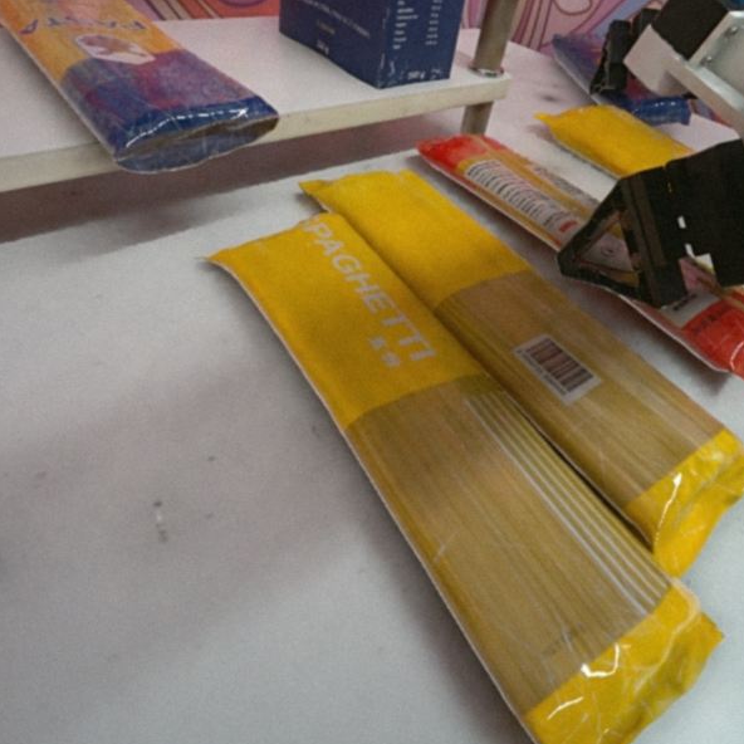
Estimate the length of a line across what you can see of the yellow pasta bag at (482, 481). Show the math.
Physical span: about 25.6 cm
Edges: (306, 219), (647, 727)
Apparent span = sqrt((647 - 306)^2 + (727 - 219)^2) = 612 px
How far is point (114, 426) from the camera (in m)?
0.210
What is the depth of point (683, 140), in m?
0.541
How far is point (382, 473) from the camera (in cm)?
18.2
